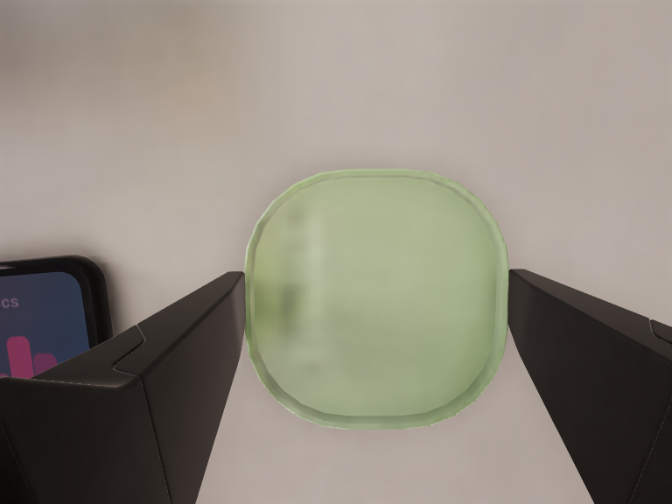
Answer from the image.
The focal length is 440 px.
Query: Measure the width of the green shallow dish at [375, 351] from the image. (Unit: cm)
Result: 6.7 cm, roughly.
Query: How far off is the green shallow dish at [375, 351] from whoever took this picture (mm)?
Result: 115 mm or so.
